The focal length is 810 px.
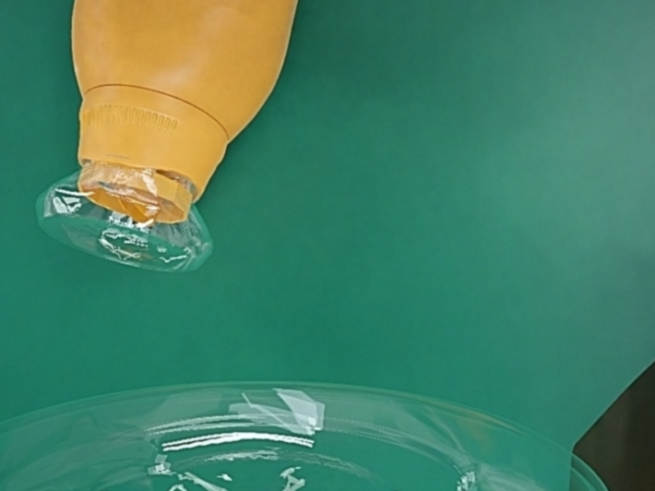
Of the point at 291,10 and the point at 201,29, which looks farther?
the point at 291,10

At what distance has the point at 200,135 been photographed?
29.9cm

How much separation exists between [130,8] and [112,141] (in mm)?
48

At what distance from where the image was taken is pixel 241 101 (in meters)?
0.308

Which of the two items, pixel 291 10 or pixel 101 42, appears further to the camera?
pixel 291 10

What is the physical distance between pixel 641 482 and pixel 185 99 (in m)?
0.249

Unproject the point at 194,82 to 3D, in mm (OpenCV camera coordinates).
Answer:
(-48, -58, 292)

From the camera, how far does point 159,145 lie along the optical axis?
290 millimetres

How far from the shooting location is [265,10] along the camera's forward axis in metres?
0.307

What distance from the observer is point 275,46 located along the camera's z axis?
31.4 cm

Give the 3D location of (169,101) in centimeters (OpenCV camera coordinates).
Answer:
(-5.7, -5.2, 29.1)

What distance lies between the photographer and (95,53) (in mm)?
294

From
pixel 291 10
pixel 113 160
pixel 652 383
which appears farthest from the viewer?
pixel 291 10

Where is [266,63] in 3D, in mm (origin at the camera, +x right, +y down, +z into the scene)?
(-23, -69, 311)

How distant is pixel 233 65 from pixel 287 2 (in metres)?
0.041

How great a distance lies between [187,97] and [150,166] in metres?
0.029

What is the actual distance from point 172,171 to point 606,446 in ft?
0.778

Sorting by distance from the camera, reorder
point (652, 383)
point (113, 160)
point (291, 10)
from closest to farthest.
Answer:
1. point (652, 383)
2. point (113, 160)
3. point (291, 10)

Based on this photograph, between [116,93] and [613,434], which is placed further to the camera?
[116,93]

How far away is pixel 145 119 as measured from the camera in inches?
11.39

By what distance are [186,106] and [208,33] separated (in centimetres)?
2.7

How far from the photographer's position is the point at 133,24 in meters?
0.291

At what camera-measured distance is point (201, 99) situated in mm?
296
